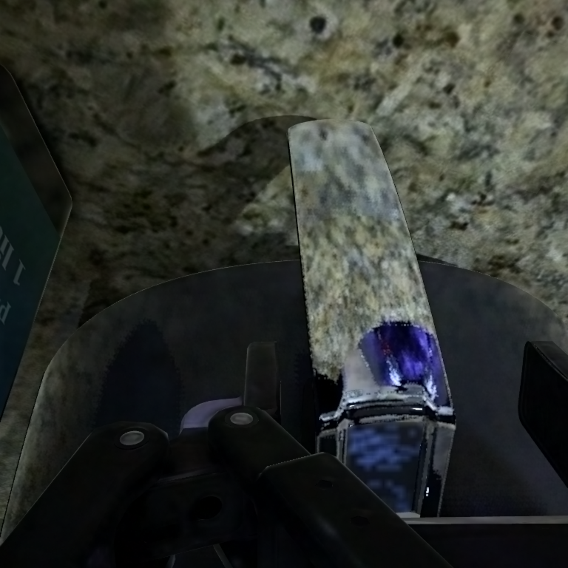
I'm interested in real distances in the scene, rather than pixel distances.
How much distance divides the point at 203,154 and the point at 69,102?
0.054 metres

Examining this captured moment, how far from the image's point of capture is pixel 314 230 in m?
0.183

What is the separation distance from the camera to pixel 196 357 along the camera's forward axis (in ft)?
0.793

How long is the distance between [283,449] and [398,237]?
8.6 cm

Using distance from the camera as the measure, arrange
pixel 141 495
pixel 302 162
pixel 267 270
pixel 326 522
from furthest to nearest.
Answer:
pixel 267 270, pixel 302 162, pixel 141 495, pixel 326 522

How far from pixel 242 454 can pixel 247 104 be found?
180mm

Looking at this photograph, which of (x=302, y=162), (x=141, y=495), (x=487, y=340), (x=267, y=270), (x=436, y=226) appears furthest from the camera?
(x=436, y=226)

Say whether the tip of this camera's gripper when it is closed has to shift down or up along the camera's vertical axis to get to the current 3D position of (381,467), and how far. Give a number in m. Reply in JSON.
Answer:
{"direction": "down", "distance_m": 0.021}

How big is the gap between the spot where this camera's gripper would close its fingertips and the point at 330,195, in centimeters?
5.3

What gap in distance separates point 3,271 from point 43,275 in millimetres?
27

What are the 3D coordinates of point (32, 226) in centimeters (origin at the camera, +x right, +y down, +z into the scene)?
(-8.8, -2.0, 24.0)

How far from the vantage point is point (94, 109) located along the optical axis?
0.854ft

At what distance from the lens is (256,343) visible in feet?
0.526

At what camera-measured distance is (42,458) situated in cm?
24.6

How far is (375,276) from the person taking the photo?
0.556 feet

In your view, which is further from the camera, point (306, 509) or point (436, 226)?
point (436, 226)

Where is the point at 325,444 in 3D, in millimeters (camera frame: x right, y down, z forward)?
(9, 35, 149)

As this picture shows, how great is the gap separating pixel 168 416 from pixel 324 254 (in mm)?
85

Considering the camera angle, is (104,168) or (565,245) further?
(565,245)

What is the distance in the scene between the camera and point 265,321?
0.822 ft

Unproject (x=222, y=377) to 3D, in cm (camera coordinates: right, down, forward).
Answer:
(-2.1, 3.2, 23.2)

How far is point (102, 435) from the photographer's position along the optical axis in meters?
0.115

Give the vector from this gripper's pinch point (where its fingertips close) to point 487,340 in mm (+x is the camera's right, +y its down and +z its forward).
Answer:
(46, 0, 79)

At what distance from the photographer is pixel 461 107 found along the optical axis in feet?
0.870

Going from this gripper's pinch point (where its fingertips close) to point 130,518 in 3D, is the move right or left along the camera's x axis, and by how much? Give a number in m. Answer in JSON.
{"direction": "left", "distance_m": 0.054}

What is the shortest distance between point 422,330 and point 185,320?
0.121m

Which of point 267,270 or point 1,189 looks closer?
point 1,189
